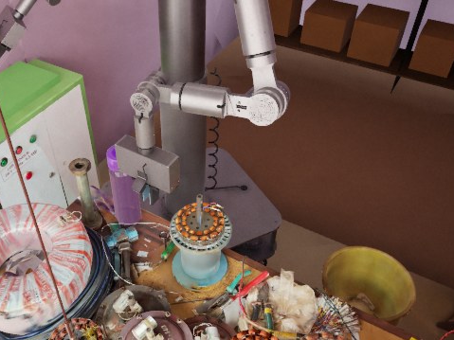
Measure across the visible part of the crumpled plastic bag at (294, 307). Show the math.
Actual size ≈ 16.2 cm
Endpoints: (255, 287), (316, 318)
Size in the image = √((316 − 255)² + (318 − 287)²) = 68 px
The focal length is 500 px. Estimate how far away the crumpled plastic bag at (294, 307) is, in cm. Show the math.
Depth = focal length × actual size ÷ size in the image = 500 × 16.2 ÷ 68 = 119.1 cm
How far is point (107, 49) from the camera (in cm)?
247.8
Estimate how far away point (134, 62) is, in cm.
272.4
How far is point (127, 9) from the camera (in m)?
2.50
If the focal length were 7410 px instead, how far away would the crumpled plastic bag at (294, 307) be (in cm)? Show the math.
Depth = focal length × actual size ÷ size in the image = 7410 × 16.2 ÷ 68 = 1765.3 cm
